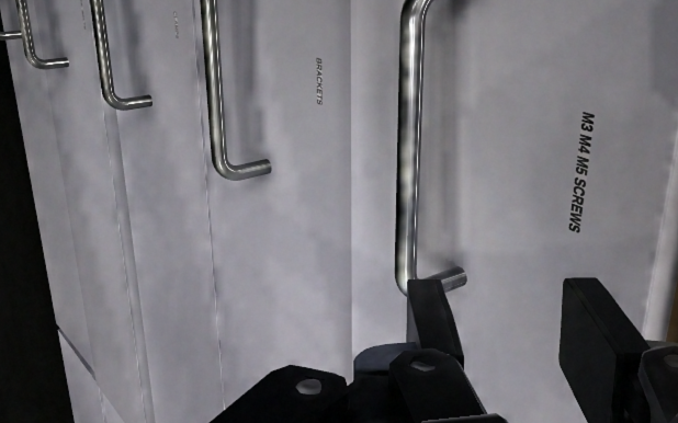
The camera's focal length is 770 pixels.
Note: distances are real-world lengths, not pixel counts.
* **measured distance the point at (278, 247) to the point at (493, 207):** 161 millimeters.
* **greater camera distance (the point at (662, 199), the point at (200, 287)):** The point at (200, 287).
* **the point at (278, 247) z-depth:** 387 millimeters.
* **distance camera to the point at (501, 124):** 237 millimeters.
